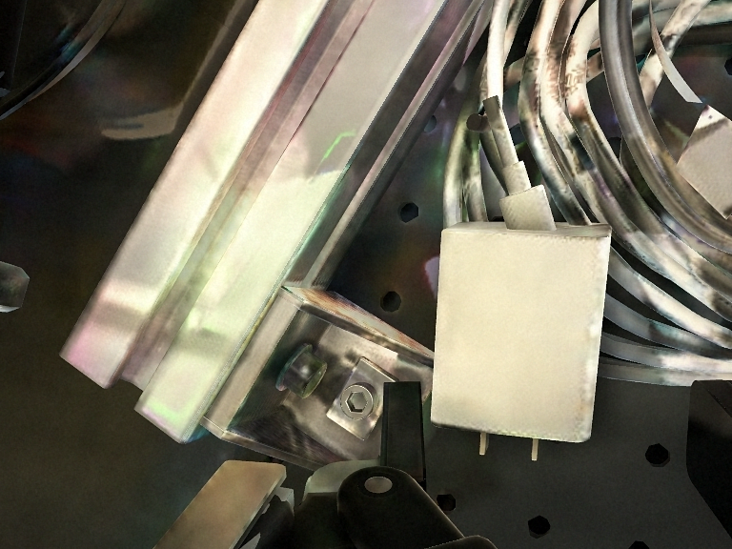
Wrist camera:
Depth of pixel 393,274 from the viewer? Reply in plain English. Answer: The distance between the lens and pixel 393,274 is 22.2 cm.
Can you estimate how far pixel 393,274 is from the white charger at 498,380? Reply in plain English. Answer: A straight line from the white charger at 498,380 to pixel 393,274 would be 5.1 cm long.
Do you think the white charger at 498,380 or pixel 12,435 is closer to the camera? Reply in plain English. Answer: Between the white charger at 498,380 and pixel 12,435, the lens is nearest to the white charger at 498,380.
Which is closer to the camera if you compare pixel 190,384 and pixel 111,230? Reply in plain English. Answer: Looking at pixel 190,384 and pixel 111,230, the camera sits closer to pixel 190,384.
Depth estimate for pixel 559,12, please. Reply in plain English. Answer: Pixel 559,12 is at a depth of 19.5 cm.
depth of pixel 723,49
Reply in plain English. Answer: The depth of pixel 723,49 is 20.2 cm.
